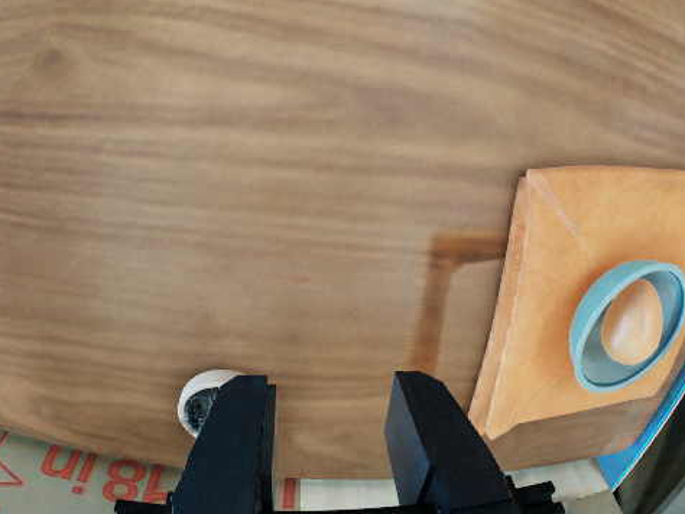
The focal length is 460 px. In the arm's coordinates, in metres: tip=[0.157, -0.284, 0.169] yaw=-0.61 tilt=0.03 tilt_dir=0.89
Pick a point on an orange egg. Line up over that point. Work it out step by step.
Orange egg: pixel (630, 334)
Where the gripper would land: (317, 273)
Error right in the image ≈ 0.139 m
Error up in the image ≈ -0.017 m
Image right, in the arm's axes = (cos(yaw), sin(yaw)) = (cos(-0.61), sin(-0.61)) = (0.820, -0.573)
Image up, in the arm's axes = (-sin(yaw), cos(yaw)) = (0.573, 0.820)
Move = error right * image right + error up * image up = 0.139 * (0.820, -0.573) + (-0.017) * (0.573, 0.820) = (0.104, -0.094) m
New position = tip + move = (0.157, -0.284) + (0.104, -0.094) = (0.261, -0.378) m
Length of the move = sqrt(0.104^2 + (-0.094)^2) = 0.140 m
Lined up to begin with (within 0.02 m)? 0.140 >= 0.02, so no
